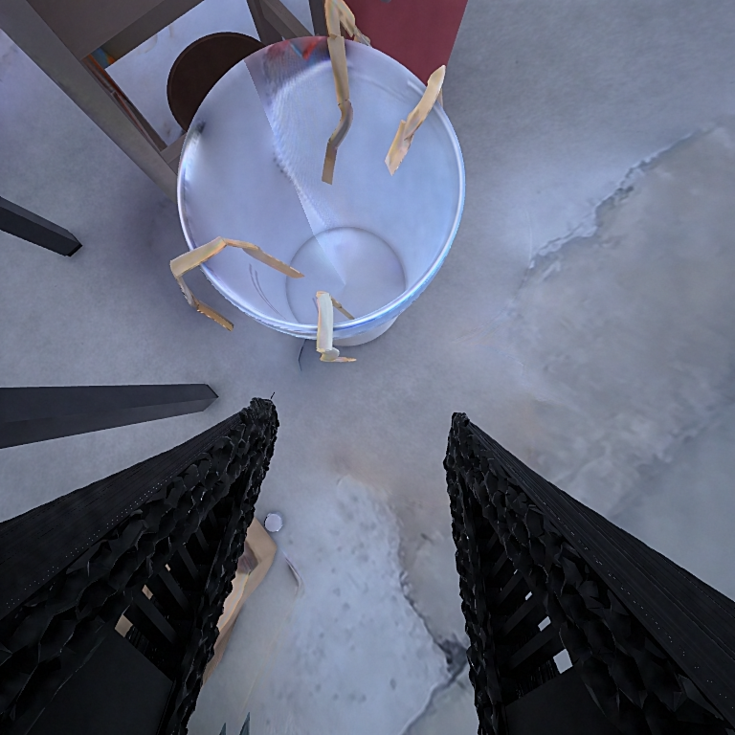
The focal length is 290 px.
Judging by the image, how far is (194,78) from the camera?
551 mm

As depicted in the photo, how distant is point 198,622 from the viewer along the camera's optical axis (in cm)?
6.3

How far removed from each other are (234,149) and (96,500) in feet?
1.482

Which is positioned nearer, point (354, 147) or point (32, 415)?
point (32, 415)

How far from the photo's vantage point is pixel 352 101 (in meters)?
0.368

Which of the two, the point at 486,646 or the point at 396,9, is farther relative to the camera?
the point at 396,9

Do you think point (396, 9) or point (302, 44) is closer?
point (302, 44)

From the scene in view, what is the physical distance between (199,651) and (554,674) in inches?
3.00

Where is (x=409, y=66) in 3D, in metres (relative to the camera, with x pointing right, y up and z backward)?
(0.073, 0.526, -0.514)

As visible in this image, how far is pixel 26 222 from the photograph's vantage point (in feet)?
1.806

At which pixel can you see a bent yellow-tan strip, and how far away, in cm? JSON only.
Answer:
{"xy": [336, 41], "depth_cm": 30.0}

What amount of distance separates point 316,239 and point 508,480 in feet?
2.236

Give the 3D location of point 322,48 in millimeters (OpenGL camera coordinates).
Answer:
(-48, 342, -315)

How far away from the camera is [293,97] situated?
36.0 cm

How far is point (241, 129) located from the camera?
0.358 m

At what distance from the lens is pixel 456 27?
0.503m

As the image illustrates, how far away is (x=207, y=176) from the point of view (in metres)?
0.338

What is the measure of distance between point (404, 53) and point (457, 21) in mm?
105
